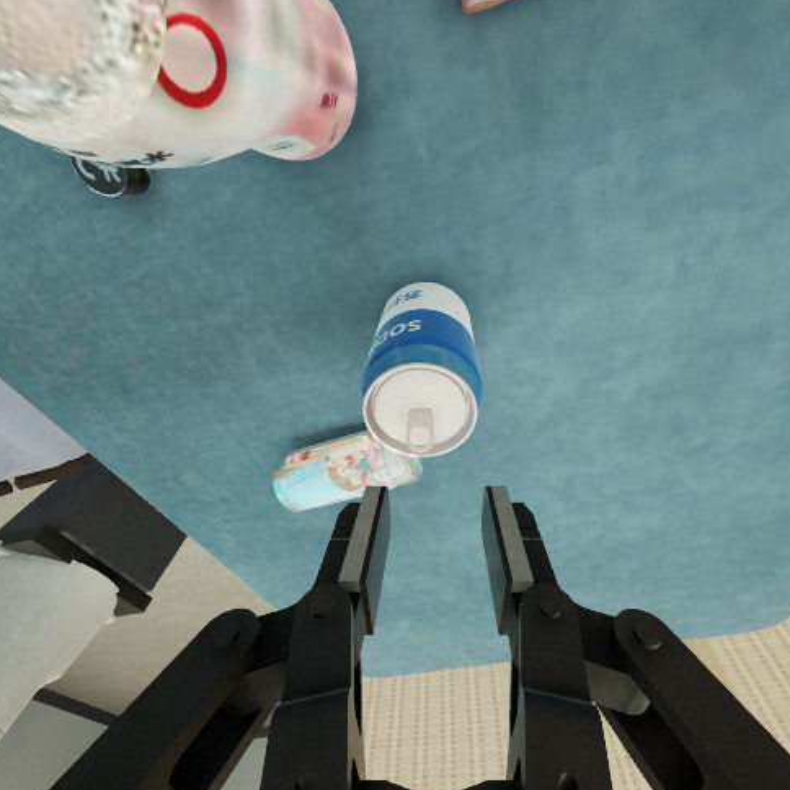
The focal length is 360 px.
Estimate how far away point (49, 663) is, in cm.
39.8
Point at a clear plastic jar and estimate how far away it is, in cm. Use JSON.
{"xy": [299, 487], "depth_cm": 29.8}
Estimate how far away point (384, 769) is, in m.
0.823
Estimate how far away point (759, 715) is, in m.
0.745
